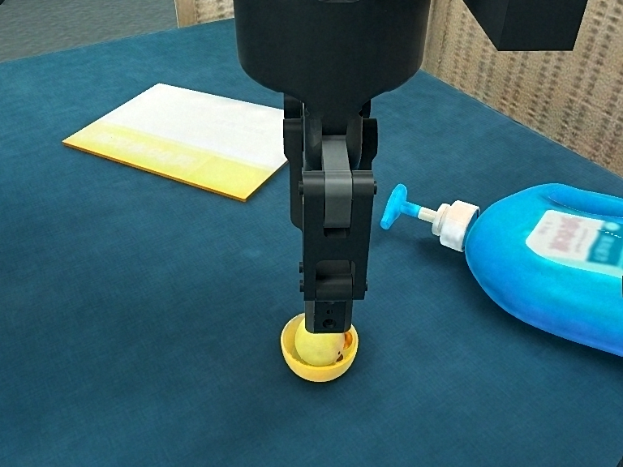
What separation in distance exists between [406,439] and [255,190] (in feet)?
0.854

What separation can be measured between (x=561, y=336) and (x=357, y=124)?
0.239 metres

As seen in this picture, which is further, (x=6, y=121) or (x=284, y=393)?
(x=6, y=121)

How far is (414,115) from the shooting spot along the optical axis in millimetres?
630

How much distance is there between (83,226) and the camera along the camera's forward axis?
0.476 metres

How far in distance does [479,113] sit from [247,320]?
1.243ft

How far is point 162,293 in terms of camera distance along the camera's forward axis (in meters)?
0.417

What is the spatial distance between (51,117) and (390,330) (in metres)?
0.442

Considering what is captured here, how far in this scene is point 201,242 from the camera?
46.2 cm

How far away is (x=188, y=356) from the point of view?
374 millimetres

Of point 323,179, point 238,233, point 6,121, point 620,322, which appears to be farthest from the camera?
point 6,121

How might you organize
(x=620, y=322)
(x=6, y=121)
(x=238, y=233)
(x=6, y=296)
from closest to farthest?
(x=620, y=322) → (x=6, y=296) → (x=238, y=233) → (x=6, y=121)

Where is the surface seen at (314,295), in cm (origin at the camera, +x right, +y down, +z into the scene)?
(0.1, 2.4, 23.0)

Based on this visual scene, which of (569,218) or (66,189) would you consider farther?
(66,189)

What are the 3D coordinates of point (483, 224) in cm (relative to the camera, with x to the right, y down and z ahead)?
(12.0, -0.7, 40.9)

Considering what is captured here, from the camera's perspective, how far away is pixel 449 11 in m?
0.968

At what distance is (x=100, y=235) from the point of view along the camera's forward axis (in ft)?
1.534

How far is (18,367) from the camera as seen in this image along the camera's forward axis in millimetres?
366

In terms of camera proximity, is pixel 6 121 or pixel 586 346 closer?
pixel 586 346

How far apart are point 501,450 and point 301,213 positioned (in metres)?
0.188

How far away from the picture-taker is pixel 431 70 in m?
1.040

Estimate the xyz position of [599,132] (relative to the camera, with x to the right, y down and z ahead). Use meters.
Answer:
(0.408, -0.143, 0.830)

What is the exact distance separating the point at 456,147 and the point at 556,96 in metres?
0.379
